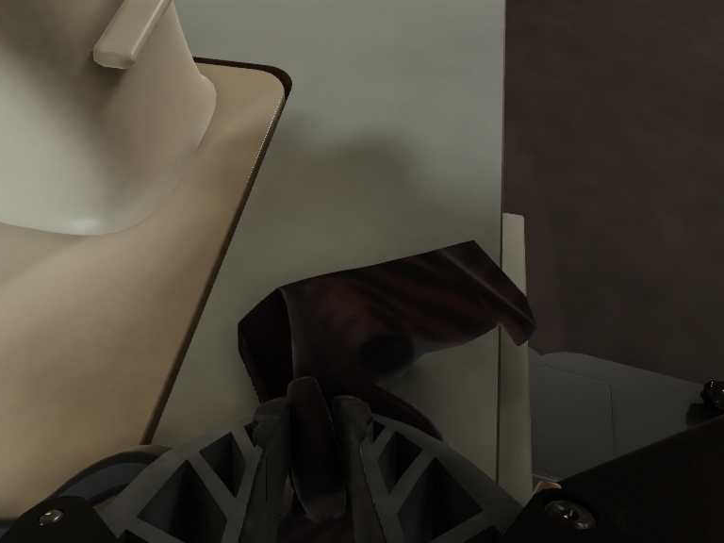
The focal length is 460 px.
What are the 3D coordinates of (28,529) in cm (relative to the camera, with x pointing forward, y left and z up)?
(4.8, 3.6, -2.8)

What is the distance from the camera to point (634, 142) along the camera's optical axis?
4.565 feet

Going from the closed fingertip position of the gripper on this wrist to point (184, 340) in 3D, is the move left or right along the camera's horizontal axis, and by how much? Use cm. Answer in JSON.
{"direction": "left", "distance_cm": 6.0}

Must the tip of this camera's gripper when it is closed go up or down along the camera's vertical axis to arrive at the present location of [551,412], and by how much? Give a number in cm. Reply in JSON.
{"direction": "down", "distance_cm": 22.1}

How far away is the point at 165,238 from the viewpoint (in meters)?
0.208

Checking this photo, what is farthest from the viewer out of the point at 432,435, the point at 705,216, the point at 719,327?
the point at 705,216

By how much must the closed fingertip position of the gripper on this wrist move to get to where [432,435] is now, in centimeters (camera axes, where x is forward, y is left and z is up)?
(0.4, -3.0, -0.2)

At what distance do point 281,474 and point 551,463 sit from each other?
866mm

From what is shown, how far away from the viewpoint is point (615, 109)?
1.471 metres

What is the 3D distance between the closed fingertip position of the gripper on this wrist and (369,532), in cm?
5.1

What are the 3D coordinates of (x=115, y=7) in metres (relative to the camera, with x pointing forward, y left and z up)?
(0.173, 0.096, 0.103)

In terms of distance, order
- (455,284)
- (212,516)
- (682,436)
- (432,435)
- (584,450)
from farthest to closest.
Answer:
(584,450) → (682,436) → (455,284) → (432,435) → (212,516)

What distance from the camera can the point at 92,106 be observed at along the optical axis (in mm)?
177

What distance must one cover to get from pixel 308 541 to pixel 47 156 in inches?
7.05

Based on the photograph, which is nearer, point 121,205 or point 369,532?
point 369,532

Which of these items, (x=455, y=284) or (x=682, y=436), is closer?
(x=455, y=284)

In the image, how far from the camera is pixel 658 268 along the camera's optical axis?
1.149m

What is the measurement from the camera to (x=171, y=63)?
22.0cm

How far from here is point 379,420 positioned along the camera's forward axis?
97 mm

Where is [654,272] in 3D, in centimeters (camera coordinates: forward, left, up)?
(114.1, -67.8, -0.4)

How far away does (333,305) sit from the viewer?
12.7cm

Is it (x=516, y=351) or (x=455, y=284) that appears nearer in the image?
(x=455, y=284)

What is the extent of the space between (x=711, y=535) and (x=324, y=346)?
1.143 feet

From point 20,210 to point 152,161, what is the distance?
6.5 centimetres

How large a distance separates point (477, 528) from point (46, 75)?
0.191 m

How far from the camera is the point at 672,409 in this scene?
2.976ft

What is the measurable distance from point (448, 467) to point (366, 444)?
0.015 m
